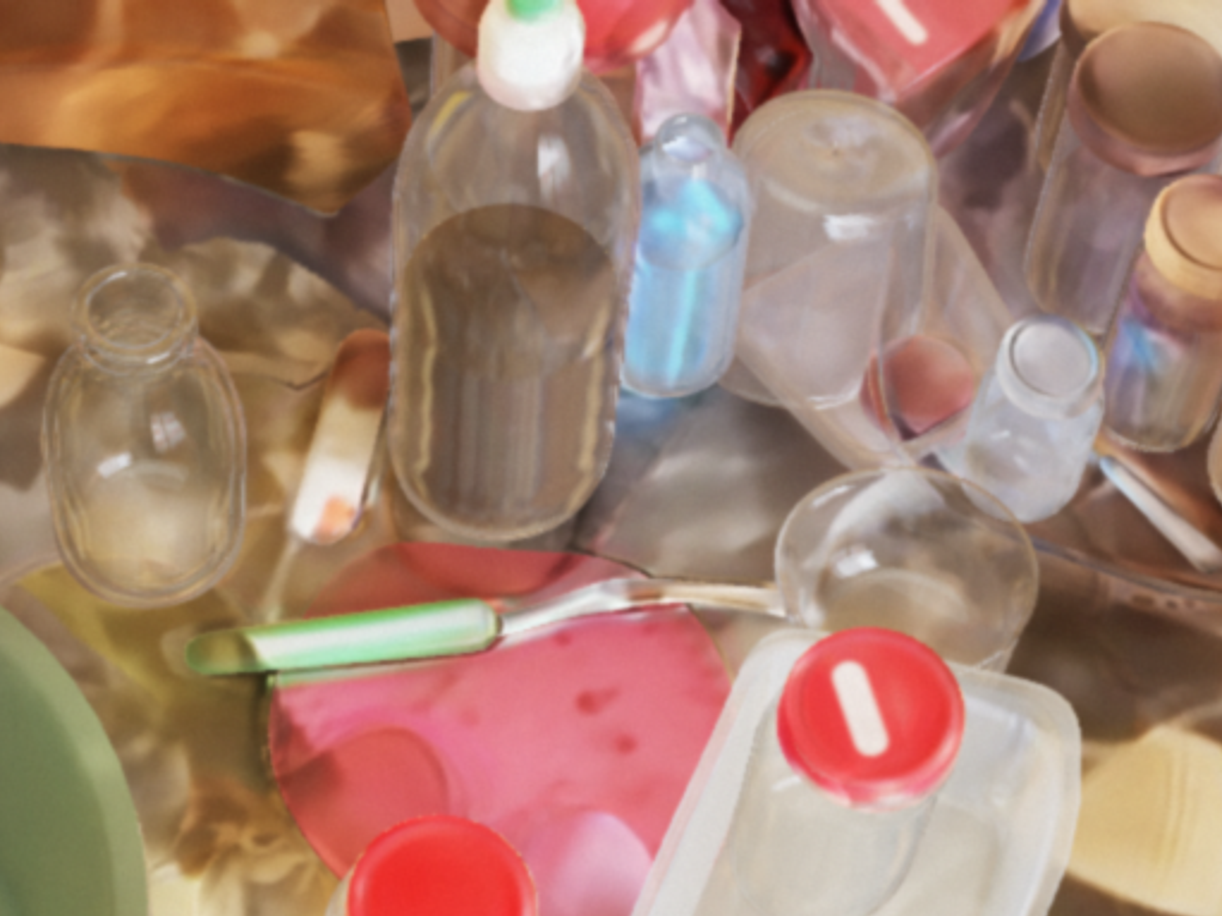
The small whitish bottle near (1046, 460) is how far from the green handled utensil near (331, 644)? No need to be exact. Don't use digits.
twenty-five centimetres

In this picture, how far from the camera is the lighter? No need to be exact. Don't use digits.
one hundred twenty-eight centimetres

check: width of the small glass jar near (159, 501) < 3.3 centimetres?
no

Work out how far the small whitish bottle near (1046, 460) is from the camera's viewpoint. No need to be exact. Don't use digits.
one hundred twenty-four centimetres

